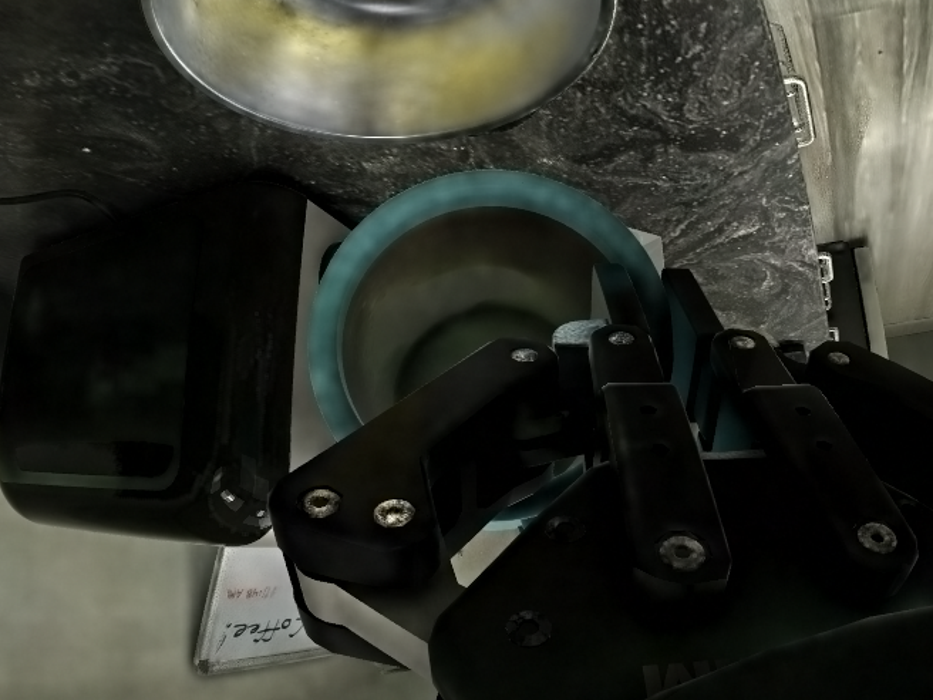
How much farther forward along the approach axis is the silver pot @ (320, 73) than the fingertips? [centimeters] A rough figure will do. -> 7
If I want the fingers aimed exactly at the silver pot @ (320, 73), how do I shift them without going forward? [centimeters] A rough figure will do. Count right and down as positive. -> (-9, -5)
